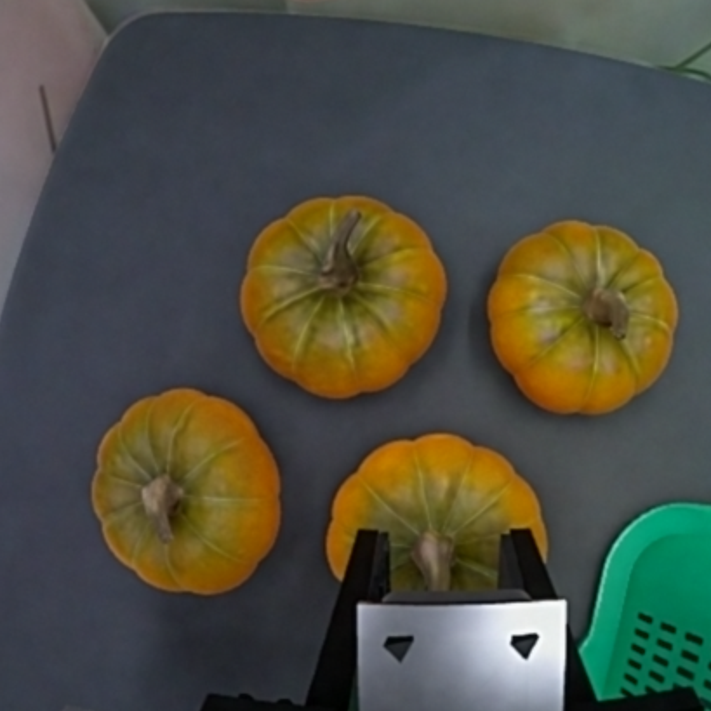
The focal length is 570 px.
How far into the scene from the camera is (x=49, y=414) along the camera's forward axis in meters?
0.265

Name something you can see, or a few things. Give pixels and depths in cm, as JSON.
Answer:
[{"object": "orange pumpkin", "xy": [322, 289], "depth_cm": 20.8}]

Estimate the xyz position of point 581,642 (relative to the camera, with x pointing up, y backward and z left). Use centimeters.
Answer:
(-12.7, -21.1, -9.3)

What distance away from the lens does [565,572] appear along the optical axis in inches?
8.74

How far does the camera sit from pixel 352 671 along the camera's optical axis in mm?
107

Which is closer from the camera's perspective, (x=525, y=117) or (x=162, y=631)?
(x=162, y=631)

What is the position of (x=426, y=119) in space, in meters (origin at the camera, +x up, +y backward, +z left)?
(0.119, -0.267, -0.034)

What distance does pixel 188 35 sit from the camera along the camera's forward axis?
298 mm

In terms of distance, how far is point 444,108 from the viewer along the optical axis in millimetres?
267

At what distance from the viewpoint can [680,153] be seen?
0.810ft

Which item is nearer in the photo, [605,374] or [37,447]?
[605,374]

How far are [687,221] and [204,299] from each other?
0.240m

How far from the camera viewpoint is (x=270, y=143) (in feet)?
0.903

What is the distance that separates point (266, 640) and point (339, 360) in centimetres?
13.5

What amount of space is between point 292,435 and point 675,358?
0.580ft

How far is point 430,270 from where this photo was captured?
207mm

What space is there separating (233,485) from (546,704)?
0.150m

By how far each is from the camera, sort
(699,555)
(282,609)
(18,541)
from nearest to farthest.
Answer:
(699,555), (282,609), (18,541)
